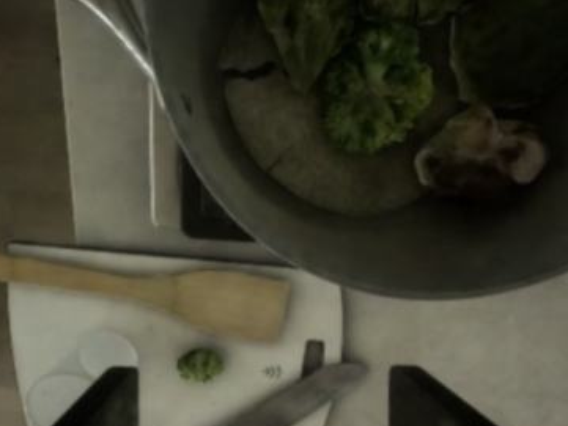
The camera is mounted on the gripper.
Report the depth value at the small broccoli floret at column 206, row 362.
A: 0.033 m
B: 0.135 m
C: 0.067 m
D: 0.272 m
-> D: 0.272 m
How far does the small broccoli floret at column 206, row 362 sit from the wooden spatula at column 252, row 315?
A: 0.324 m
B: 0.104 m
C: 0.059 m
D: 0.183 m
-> C: 0.059 m
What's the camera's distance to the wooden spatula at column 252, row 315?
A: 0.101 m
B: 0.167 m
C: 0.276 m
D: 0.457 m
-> C: 0.276 m
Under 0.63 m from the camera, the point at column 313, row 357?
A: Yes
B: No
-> A: Yes
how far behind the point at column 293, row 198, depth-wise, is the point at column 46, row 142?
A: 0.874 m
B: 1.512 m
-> A: 0.874 m
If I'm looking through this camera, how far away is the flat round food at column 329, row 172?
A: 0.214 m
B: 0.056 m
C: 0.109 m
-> A: 0.214 m
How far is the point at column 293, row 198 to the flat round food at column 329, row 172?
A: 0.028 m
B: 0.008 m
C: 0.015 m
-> A: 0.028 m
